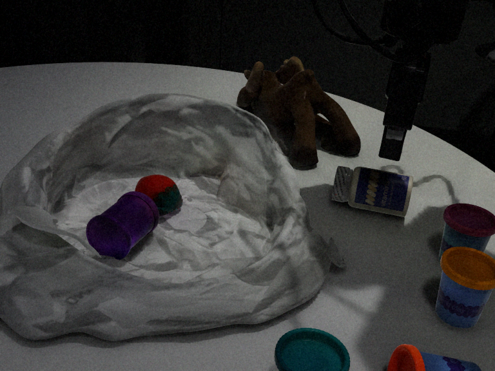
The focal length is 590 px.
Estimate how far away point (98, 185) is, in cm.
65.0
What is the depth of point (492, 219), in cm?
56.5
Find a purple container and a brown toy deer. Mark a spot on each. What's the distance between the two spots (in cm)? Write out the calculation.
Purple container: pixel (124, 221), depth: about 53.0 cm
Brown toy deer: pixel (285, 105), depth: about 79.4 cm
Offset in the image plane: about 21.5 cm
Depth offset = 79.4 - 53.0 = 26.4 cm
Straight-line distance = sqrt(offset in the image plane^2 + depth offset^2) = sqrt(21.5^2 + 26.4^2) = 34.0 cm
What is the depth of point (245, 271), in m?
0.507
